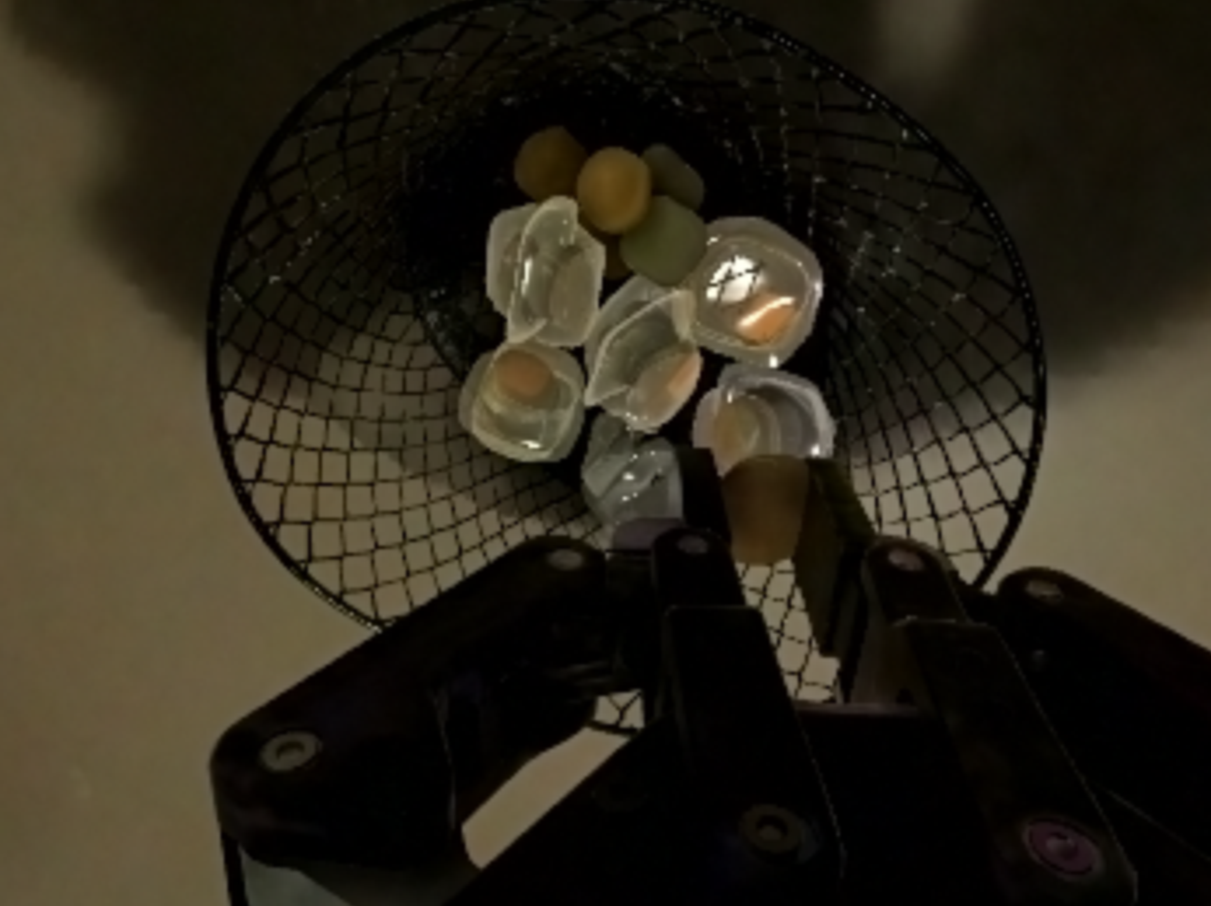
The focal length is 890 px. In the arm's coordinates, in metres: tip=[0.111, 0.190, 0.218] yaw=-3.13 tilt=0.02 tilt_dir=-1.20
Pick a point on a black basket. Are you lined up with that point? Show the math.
Black basket: at (547, 103)
Spot straight below the gripper: (706, 343)
Error right in the image ≈ -0.054 m
Error up in the image ≈ 0.068 m
Image right, in the arm's axes = (cos(yaw), sin(yaw)) = (cos(-3.13), sin(-3.13)) = (-1.000, -0.012)
Image up, in the arm's axes = (-sin(yaw), cos(yaw)) = (0.012, -1.000)
Move = error right × image right + error up × image up = -0.054 × (-1.000, -0.012) + 0.068 × (0.012, -1.000) = (0.055, -0.067) m
New position = tip + move = (0.111, 0.190) + (0.055, -0.067) = (0.166, 0.123) m
Length of the move = √(0.055² + (-0.067)²) = 0.087 m
Lined up (within 0.02 m)? 0.087 ≥ 0.02, so no
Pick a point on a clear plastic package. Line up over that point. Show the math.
Clear plastic package: at (554, 250)
Spot straight below the gripper: (706, 343)
Error right in the image ≈ -0.049 m
Error up in the image ≈ 0.029 m
Image right, in the arm's axes = (cos(yaw), sin(yaw)) = (cos(-3.13), sin(-3.13)) = (-1.000, -0.012)
Image up, in the arm's axes = (-sin(yaw), cos(yaw)) = (0.012, -1.000)
Move = error right × image right + error up × image up = -0.049 × (-1.000, -0.012) + 0.029 × (0.012, -1.000) = (0.049, -0.028) m
New position = tip + move = (0.111, 0.190) + (0.049, -0.028) = (0.160, 0.162) m
Length of the move = √(0.049² + (-0.028)²) = 0.056 m
Lined up before the move (within 0.02 m)? 0.056 ≥ 0.02, so no
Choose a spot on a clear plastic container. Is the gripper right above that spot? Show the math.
Clear plastic container: at (750, 306)
Spot straight below the gripper: (706, 343)
Error right in the image ≈ 0.011 m
Error up in the image ≈ 0.017 m
Image right, in the arm's axes = (cos(yaw), sin(yaw)) = (cos(-3.13), sin(-3.13)) = (-1.000, -0.012)
Image up, in the arm's axes = (-sin(yaw), cos(yaw)) = (0.012, -1.000)
Move = error right × image right + error up × image up = 0.011 × (-1.000, -0.012) + 0.017 × (0.012, -1.000) = (-0.011, -0.017) m
New position = tip + move = (0.111, 0.190) + (-0.011, -0.017) = (0.100, 0.173) m
Length of the move = √((-0.011)² + (-0.017)²) = 0.02025 m
Lined up (within 0.02 m)? 0.02025 ≥ 0.02, so no
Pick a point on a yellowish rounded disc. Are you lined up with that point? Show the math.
Yellowish rounded disc: at (621, 190)
Spot straight below the gripper: (706, 343)
Error right in the image ≈ -0.030 m
Error up in the image ≈ 0.045 m
Image right, in the arm's axes = (cos(yaw), sin(yaw)) = (cos(-3.13), sin(-3.13)) = (-1.000, -0.012)
Image up, in the arm's axes = (-sin(yaw), cos(yaw)) = (0.012, -1.000)
Move = error right × image right + error up × image up = -0.030 × (-1.000, -0.012) + 0.045 × (0.012, -1.000) = (0.031, -0.045) m
New position = tip + move = (0.111, 0.190) + (0.031, -0.045) = (0.142, 0.145) m
Length of the move = √(0.031² + (-0.045)²) = 0.055 m
Lined up (within 0.02 m)? 0.055 ≥ 0.02, so no
